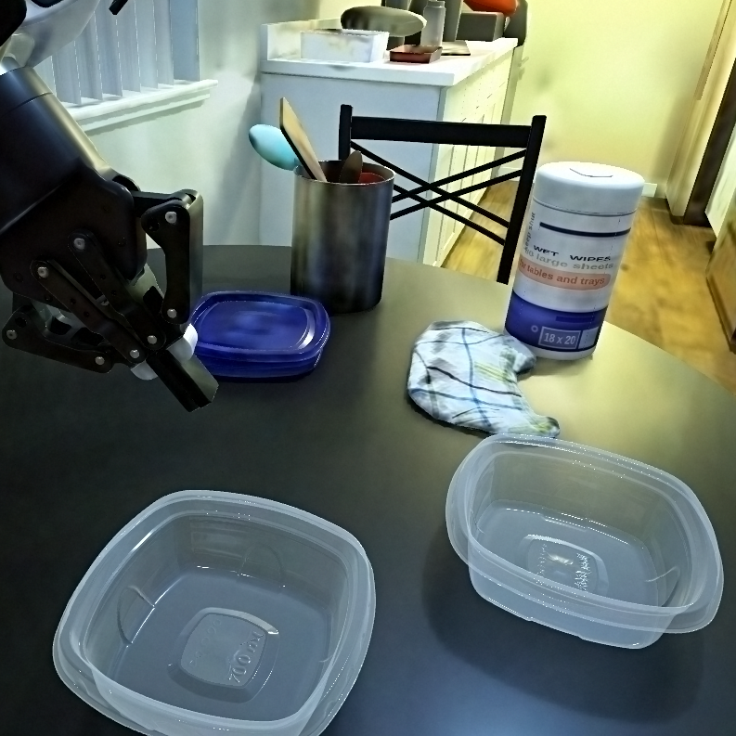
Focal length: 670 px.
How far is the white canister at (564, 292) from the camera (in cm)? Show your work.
True span ≈ 17.4 cm
Edge pixels: (550, 359), (582, 211)
Span in the image = √((582 - 550)² + (359 - 211)²) = 151 px
Distance from the camera = focal length · true span / span in the image = 670 · 17.4 / 151 = 77.2 cm
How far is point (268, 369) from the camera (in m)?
0.73
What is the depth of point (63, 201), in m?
0.30
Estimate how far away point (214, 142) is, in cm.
213.7
